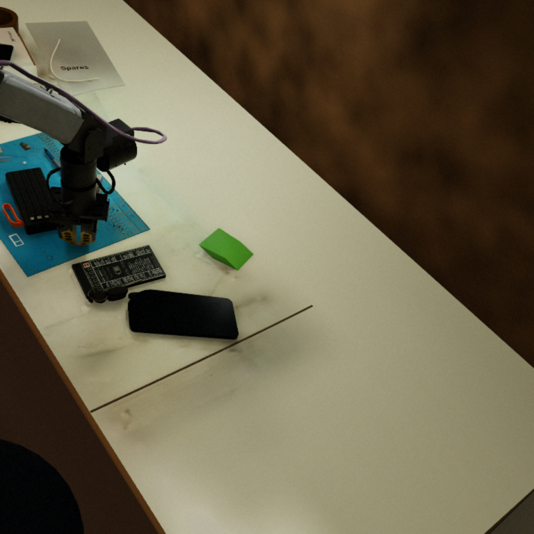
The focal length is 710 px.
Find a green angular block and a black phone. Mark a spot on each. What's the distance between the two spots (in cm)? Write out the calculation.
Green angular block: at (228, 249), depth ≈ 128.5 cm
Black phone: at (182, 315), depth ≈ 116.9 cm
Gap in the image plane ≈ 13.6 cm
Depth gap = 128.5 - 116.9 = 11.6 cm
Distance = √(gap in the image plane² + depth gap²) = √(13.6² + 11.6²) = 17.9 cm
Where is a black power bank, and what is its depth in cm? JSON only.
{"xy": [37, 229], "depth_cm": 125.4}
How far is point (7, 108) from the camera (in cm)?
92.3
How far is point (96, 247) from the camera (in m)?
1.260
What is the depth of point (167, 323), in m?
1.155
